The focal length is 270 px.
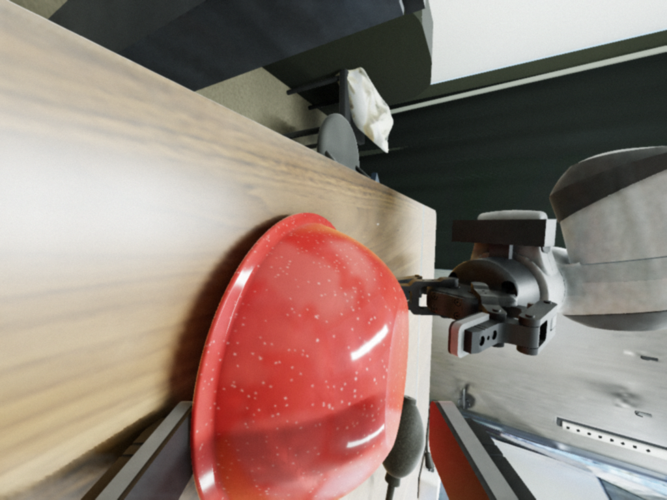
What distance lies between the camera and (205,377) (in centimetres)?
8.9

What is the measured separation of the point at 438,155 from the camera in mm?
1736

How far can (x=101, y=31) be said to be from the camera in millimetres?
453

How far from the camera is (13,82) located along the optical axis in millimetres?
60

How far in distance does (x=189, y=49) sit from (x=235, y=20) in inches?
4.44

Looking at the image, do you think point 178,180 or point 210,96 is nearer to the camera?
point 178,180

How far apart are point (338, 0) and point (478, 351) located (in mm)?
422

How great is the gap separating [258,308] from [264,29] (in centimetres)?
45.0

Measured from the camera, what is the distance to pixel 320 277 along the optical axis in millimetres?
111

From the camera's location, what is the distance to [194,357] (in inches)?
4.08

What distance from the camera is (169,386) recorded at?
0.096 meters

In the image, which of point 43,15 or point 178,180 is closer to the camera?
point 178,180

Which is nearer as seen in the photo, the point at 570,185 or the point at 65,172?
the point at 65,172

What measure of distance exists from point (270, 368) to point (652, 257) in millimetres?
344

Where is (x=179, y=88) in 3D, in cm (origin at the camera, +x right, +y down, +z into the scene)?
(-5.5, -5.7, 9.4)

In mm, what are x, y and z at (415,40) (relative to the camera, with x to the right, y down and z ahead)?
(349, -887, 1123)

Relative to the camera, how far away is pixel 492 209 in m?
1.628
